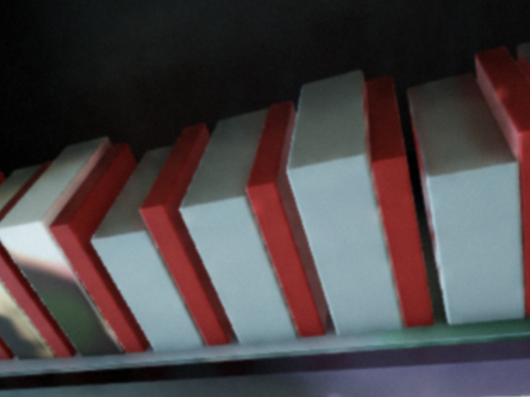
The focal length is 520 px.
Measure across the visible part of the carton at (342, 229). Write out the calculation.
Actual span: about 22.5 cm
Endpoints: (318, 81), (359, 332)
Span in the image = sqrt((359 - 318)^2 + (332 - 81)^2) = 254 px
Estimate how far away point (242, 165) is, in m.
0.43
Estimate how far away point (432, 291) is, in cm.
46.4
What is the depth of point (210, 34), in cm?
62.1
